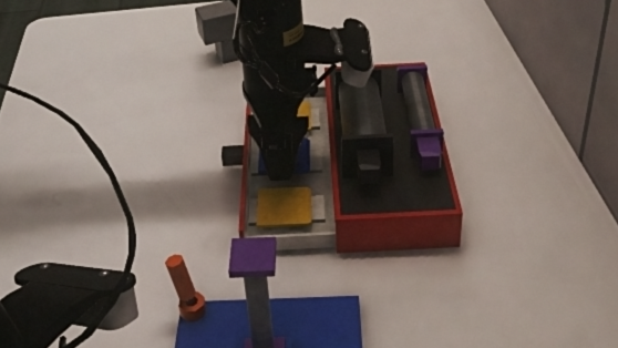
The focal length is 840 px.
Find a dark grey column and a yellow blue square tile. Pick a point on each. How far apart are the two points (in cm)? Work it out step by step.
Dark grey column: pixel (368, 123), depth ≈ 75.9 cm
Yellow blue square tile: pixel (279, 211), depth ≈ 76.9 cm
Difference in the image plane ≈ 11.4 cm
Depth difference = 76.9 - 75.9 = 1.0 cm
Total distance = √(difference in the image plane² + depth difference²) = √(11.4² + 1.0²) = 11.4 cm
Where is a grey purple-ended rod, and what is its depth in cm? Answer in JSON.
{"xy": [422, 128], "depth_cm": 77.7}
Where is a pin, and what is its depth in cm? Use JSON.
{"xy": [173, 262], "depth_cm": 65.1}
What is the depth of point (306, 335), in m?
0.657
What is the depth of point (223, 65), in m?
0.999
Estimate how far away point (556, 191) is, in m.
0.799
